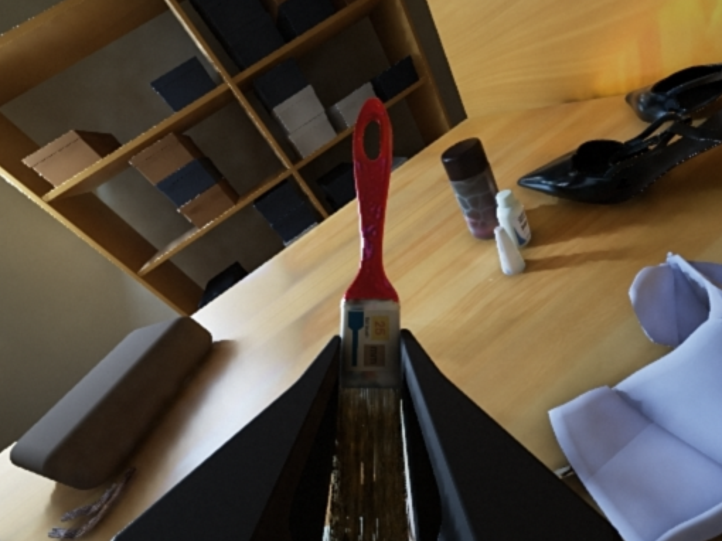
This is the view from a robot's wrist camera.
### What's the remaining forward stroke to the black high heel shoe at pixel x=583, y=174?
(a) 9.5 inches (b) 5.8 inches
a

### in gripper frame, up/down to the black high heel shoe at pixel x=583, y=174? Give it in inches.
up: 0.6 inches

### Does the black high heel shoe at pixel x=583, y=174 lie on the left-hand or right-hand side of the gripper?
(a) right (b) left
a

